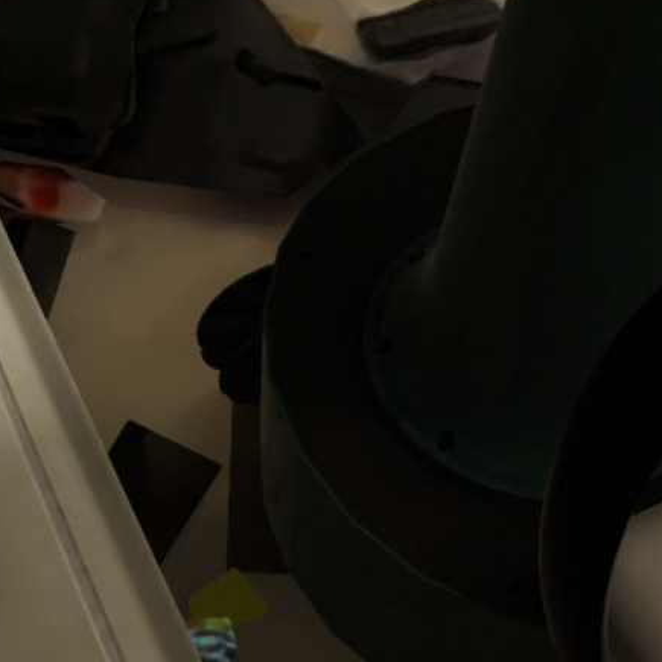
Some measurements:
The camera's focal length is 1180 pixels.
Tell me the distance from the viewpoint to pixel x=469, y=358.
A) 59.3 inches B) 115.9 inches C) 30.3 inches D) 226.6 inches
C
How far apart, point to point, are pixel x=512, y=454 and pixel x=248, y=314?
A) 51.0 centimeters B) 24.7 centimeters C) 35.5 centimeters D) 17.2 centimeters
C
